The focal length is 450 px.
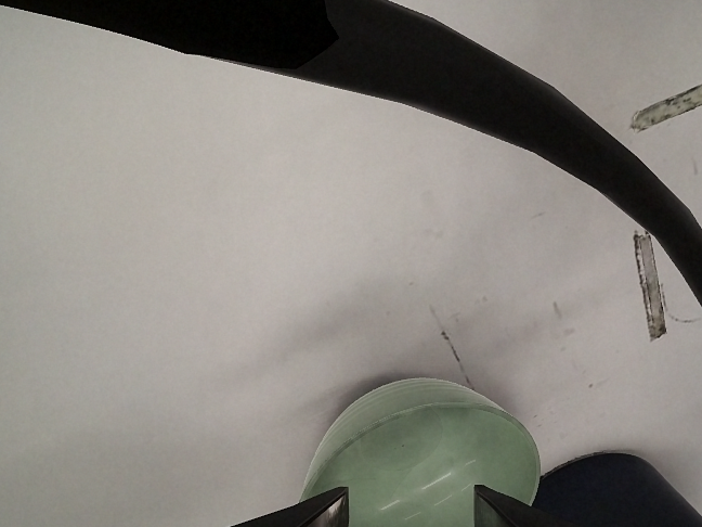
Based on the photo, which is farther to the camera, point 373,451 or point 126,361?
point 373,451

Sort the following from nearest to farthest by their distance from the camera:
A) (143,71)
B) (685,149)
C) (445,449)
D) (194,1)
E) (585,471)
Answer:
1. (194,1)
2. (143,71)
3. (685,149)
4. (445,449)
5. (585,471)

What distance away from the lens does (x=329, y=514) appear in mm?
142

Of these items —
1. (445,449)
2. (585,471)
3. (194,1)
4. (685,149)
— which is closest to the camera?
(194,1)

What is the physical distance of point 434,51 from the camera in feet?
0.06

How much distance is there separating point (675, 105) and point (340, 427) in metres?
0.25

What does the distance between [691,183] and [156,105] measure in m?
0.29

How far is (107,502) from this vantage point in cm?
27.2

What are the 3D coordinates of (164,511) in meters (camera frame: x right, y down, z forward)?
(-0.107, 0.145, 0.280)

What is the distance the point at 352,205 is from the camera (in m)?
0.23

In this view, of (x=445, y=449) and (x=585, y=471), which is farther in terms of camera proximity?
(x=585, y=471)

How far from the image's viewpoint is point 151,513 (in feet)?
0.92

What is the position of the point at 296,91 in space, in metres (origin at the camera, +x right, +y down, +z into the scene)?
(-0.022, -0.075, 0.205)

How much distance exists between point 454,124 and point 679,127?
0.448 feet

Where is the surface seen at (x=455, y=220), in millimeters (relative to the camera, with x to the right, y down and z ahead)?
(57, -23, 237)

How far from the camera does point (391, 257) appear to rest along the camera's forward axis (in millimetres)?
240

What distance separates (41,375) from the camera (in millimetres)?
238

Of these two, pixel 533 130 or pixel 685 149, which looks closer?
pixel 533 130

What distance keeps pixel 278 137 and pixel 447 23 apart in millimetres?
92

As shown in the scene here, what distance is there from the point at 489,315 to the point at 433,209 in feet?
0.25

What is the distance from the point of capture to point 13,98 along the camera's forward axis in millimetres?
195

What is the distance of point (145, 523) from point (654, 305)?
0.35 m

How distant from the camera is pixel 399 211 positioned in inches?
9.10
